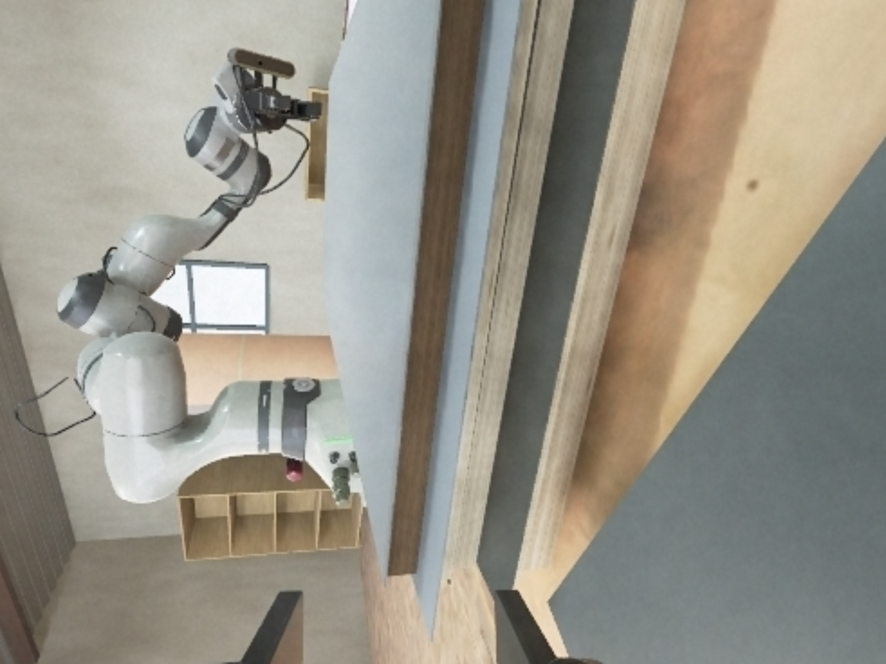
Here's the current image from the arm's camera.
(1) In the photo, does pixel (623, 110) appear to the left of the hand? Return a boolean.
Solution: false
(2) sideways + vertical offset from gripper axis to pixel (737, 215)
Give it in cm.
Solution: right 11.3 centimeters; up 12.5 centimeters
(3) Is pixel (661, 457) left or right of the gripper, and by how much in cm?
Solution: right 8.6 centimeters
(4) Estimate depth: pixel (737, 215). Give it in cm.
Solution: roughly 15.6 centimeters
(5) How far must you still advance to be level with pixel (623, 110) in cm?
Solution: roughly 3.0 centimeters
